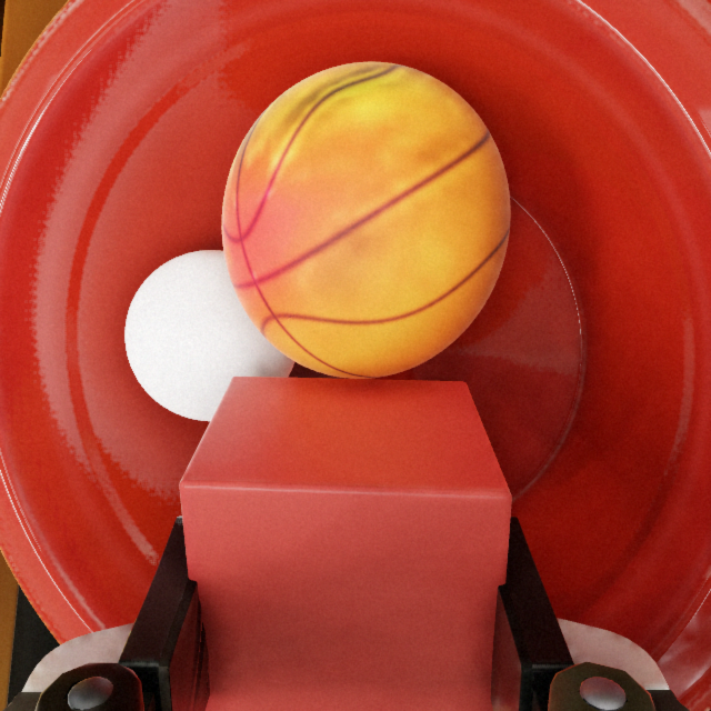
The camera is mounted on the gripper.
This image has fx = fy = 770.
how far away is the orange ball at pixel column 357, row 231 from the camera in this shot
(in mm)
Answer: 127
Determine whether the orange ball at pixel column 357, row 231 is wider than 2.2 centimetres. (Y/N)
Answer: Y
